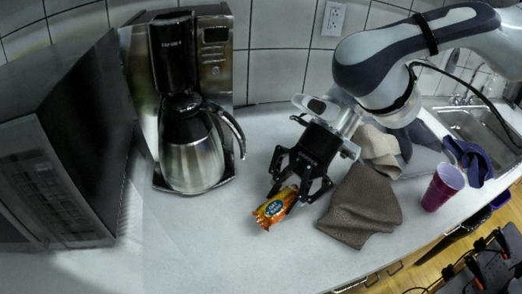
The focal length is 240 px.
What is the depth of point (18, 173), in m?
0.204
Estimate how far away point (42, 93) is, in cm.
21.2
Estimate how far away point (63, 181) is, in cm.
24.8
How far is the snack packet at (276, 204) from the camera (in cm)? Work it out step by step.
True size ≈ 4.3 cm
Edges: (271, 197), (285, 214)
Size in the image = √((285 - 271)² + (214 - 197)²) = 22 px
Depth = focal length · true size / size in the image = 240 · 4.3 / 22 = 46.9 cm
